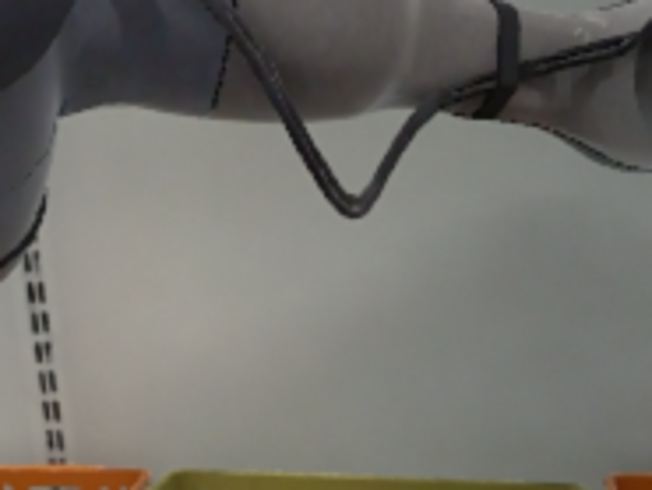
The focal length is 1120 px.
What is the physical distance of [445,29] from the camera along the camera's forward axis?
613 millimetres

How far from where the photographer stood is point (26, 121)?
41.8 centimetres

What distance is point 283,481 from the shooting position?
0.753 m

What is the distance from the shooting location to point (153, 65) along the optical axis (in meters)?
0.480

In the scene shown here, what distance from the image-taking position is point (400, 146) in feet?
1.914

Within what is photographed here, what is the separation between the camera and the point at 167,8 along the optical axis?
46.8 cm
